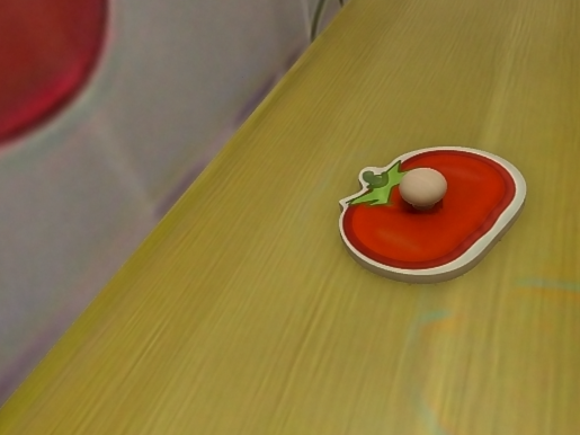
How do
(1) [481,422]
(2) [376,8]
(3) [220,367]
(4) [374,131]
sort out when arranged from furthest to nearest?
(2) [376,8], (4) [374,131], (3) [220,367], (1) [481,422]

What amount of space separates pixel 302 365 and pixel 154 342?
0.139 feet

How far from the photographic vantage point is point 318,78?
9.27 inches

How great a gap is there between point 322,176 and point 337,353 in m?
0.07

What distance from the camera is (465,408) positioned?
10.3 cm

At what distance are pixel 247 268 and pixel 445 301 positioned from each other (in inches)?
2.26

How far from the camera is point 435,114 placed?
190mm

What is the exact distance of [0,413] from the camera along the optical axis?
127 millimetres

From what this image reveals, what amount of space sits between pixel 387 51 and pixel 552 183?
0.12 meters

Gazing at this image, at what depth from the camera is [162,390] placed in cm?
12.2

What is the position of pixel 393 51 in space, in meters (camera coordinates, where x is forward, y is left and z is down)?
(0.241, -0.051, -0.082)

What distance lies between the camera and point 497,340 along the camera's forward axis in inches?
4.46

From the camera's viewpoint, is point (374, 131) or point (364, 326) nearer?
point (364, 326)

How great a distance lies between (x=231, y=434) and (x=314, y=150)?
0.362 ft

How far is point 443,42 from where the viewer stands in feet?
0.78

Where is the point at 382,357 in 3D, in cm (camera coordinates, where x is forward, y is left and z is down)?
(11.6, -2.2, 3.3)

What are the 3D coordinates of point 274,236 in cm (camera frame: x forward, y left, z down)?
(15.6, 0.5, 0.6)

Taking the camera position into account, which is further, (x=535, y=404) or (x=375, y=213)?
(x=375, y=213)

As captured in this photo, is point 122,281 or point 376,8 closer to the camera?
point 122,281

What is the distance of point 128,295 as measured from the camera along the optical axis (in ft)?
0.49

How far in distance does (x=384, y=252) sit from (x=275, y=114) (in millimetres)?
103

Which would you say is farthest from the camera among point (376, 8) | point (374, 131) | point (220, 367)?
point (376, 8)

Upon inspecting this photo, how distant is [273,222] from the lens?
0.530ft
